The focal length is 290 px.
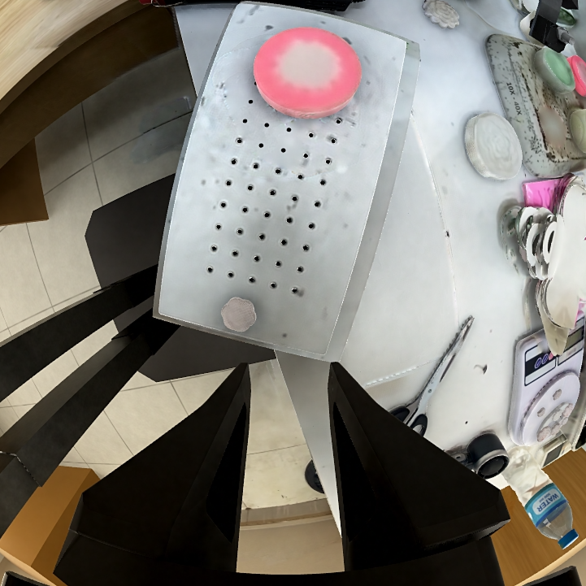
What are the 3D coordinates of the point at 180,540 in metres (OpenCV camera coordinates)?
(-0.018, 0.040, 0.033)

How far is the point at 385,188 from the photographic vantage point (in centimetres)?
17.5

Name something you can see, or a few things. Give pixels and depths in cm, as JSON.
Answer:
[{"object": "off-white round disc", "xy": [488, 145], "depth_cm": 22.3}, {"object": "small flower-shaped disc", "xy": [237, 308], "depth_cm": 12.8}, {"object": "plastic water bottle", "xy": [523, 468], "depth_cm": 30.8}]

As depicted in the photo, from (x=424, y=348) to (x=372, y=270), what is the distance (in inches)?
4.40

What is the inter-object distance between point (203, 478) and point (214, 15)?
1.220 feet

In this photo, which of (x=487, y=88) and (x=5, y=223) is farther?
(x=5, y=223)

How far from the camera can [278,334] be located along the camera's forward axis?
137 millimetres

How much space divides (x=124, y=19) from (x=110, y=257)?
70.4cm

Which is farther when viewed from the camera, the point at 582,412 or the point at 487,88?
the point at 582,412

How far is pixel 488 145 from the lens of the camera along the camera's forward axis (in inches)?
8.80

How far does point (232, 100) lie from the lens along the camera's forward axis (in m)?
0.109

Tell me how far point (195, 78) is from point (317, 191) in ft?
0.742

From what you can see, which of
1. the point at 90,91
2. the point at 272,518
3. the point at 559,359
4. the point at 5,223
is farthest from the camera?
the point at 272,518

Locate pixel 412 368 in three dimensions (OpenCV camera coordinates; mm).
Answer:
(137, 86, 309)

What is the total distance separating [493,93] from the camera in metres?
0.225

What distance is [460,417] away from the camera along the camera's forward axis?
13.08 inches

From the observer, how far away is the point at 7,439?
0.592 ft

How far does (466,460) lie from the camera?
0.317 metres
